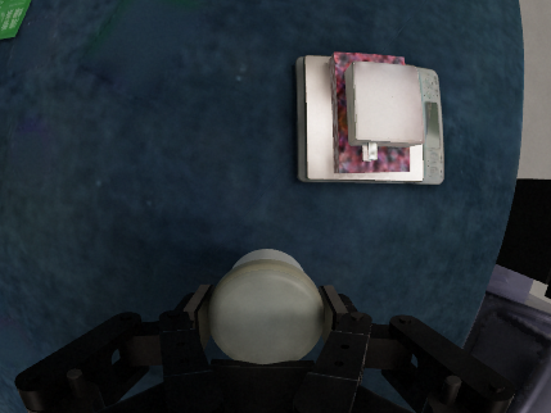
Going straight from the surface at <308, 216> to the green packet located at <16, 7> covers 17.5 in.
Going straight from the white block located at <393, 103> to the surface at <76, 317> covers 13.7 in.
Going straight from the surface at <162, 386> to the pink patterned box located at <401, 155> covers 8.0 in.
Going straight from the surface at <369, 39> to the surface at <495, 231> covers 8.9 in.
